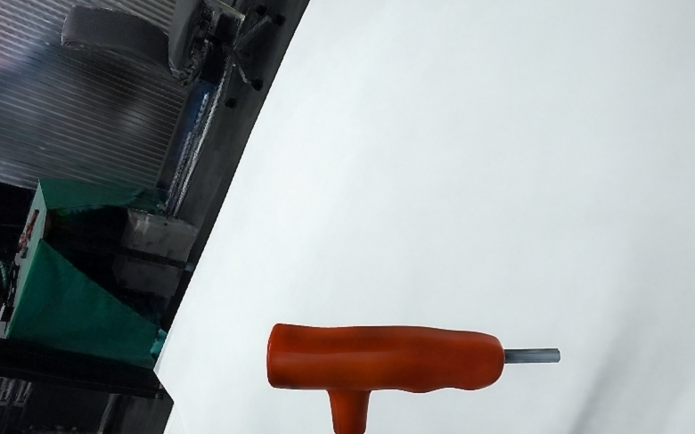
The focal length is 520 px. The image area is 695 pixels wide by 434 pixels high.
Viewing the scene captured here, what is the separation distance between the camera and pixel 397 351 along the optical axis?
0.503ft

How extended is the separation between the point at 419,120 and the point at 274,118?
0.228 meters

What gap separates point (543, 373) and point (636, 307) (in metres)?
0.052

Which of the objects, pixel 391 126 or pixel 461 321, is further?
pixel 391 126

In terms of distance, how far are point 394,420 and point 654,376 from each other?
0.151 meters

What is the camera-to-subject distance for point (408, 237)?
0.332m

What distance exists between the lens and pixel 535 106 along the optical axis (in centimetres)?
27.7

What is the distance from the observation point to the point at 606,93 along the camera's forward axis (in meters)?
0.244

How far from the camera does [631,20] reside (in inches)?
9.60

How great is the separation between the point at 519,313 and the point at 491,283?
0.079 ft

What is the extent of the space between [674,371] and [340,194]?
272mm

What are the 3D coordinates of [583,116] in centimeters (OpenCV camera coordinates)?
(11.6, -4.9, 25.1)

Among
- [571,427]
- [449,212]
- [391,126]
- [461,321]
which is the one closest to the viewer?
[571,427]

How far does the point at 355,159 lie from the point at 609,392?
257 mm

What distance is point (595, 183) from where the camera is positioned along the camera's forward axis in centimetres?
23.5

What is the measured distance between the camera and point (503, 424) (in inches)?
9.33

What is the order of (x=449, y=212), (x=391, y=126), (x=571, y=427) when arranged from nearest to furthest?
(x=571, y=427) < (x=449, y=212) < (x=391, y=126)

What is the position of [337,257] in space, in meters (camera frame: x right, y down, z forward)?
(-0.006, 0.032, 0.393)

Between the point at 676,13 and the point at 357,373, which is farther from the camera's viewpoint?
the point at 676,13

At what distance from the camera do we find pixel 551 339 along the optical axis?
0.755 ft

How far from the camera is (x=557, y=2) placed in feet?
0.936

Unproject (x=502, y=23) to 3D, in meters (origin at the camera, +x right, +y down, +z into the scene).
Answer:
(0.094, -0.116, 0.317)
